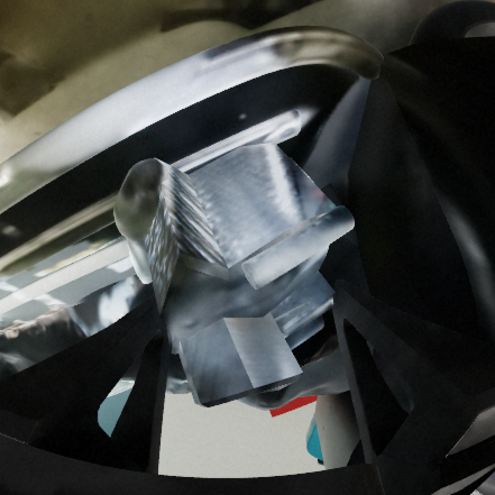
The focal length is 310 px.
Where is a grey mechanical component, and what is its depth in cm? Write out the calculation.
Pixel: (213, 234)
Endpoints: (156, 299), (351, 214)
Size in pixels = √((351 − 156)² + (299 − 214)²) = 213 px
Physical size ≈ 5.8 cm
Depth = focal length × physical size ÷ size in pixels = 310 × 5.8 ÷ 213 = 8.4 cm
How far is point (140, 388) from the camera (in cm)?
8.4
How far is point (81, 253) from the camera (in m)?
0.159
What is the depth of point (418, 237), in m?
0.105
